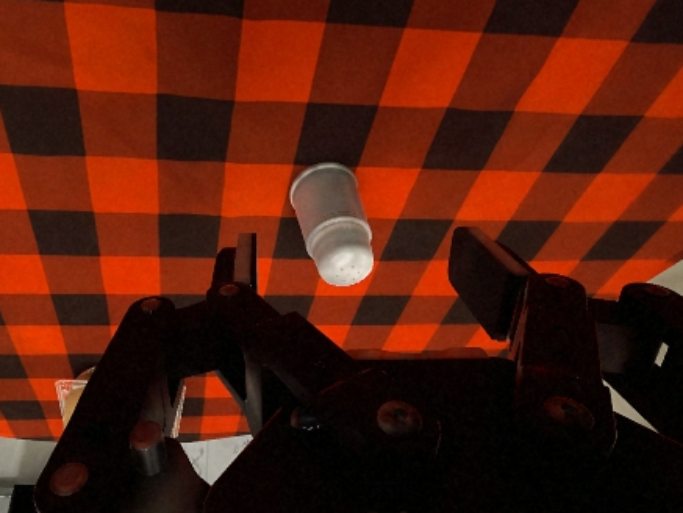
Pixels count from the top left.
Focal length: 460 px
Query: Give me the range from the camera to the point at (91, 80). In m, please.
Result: 0.207 metres
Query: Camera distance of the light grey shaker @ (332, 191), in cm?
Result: 26.0 centimetres
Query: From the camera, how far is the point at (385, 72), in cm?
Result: 24.6 centimetres
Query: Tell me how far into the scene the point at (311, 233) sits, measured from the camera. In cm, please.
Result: 24.9 centimetres
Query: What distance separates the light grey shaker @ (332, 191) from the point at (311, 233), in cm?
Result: 2.8 centimetres
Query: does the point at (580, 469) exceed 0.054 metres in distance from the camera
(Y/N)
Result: Y
